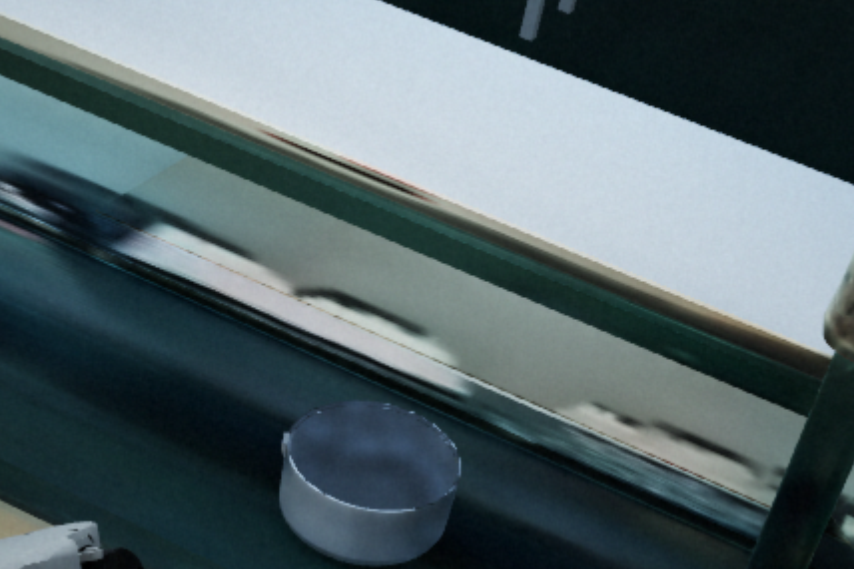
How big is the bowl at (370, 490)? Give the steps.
Actual size ≈ 17.3 cm
Edges: (281, 483), (458, 483)
Apparent size = 458 − 281 = 177 px
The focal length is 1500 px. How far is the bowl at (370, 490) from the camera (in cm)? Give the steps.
Distance = focal length × actual size / apparent size = 1500 × 17.3 / 177 = 146.6 cm
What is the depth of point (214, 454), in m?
1.52
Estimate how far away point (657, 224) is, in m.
1.18
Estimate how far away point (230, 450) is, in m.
1.53
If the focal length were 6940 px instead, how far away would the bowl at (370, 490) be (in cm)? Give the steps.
Distance = focal length × actual size / apparent size = 6940 × 17.3 / 177 = 678.3 cm
